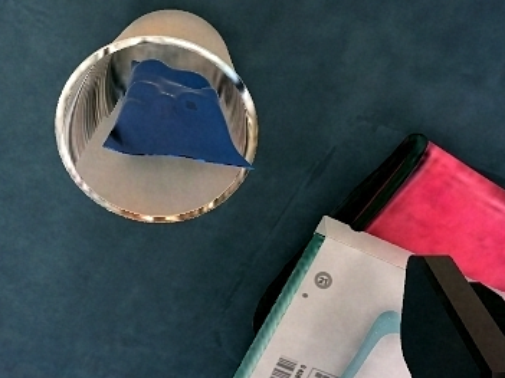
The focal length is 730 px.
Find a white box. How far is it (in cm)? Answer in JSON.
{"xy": [334, 276], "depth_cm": 35.7}
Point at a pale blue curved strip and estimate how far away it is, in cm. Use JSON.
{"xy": [389, 319], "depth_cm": 35.4}
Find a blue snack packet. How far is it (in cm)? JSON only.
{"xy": [166, 98], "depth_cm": 28.3}
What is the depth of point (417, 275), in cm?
13.0
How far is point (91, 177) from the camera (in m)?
0.292
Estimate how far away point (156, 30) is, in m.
0.286
